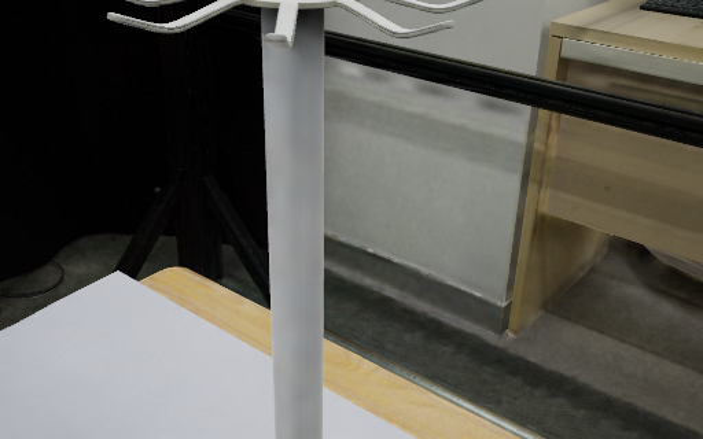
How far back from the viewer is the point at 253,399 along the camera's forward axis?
68.4 centimetres

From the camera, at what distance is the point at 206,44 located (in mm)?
1696

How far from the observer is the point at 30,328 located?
772 mm

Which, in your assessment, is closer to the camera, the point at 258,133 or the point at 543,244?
the point at 543,244

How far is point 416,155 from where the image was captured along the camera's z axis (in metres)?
1.802

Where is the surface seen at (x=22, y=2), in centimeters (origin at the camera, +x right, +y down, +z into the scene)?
(-77.5, -51.3, 181.6)

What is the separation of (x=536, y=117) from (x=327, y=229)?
2.291 ft

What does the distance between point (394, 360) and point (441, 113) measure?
1.840 feet

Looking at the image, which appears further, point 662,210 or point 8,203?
point 8,203

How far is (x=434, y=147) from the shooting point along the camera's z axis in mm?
1761

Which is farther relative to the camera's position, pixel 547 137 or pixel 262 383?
pixel 547 137

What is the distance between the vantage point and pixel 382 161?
1875 mm

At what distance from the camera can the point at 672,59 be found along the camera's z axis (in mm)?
1373

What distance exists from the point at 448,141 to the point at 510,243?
0.872 ft

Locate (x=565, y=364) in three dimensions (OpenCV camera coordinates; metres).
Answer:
(0.478, 0.324, 1.726)

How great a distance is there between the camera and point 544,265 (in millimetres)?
1811

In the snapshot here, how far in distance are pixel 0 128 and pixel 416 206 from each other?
3.292 ft
